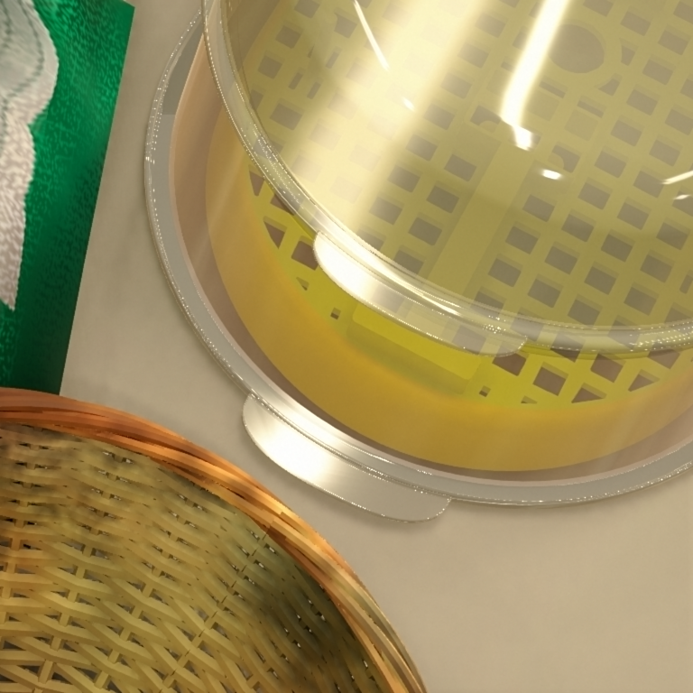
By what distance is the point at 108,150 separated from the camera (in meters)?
0.696

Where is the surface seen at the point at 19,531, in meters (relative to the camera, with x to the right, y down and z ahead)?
(-0.071, 0.040, 0.608)

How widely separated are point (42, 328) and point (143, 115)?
0.086m

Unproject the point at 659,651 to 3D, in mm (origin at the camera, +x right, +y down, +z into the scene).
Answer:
(74, 72, 661)

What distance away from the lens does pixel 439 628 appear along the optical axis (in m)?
0.652

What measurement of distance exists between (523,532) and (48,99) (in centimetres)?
15.3

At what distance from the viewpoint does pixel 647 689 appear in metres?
0.655

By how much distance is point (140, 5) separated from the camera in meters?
0.718

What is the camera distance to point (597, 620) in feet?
2.170

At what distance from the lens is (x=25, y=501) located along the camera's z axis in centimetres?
60.3

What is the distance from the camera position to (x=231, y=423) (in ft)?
2.188

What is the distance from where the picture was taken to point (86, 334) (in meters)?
0.670

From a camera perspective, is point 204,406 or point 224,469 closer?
point 224,469

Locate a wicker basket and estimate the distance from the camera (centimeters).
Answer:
[77,469], 59.9 centimeters

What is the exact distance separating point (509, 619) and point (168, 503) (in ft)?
0.334

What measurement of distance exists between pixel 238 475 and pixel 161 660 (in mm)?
51

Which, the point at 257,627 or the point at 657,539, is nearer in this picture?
the point at 257,627

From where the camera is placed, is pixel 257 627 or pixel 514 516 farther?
pixel 514 516
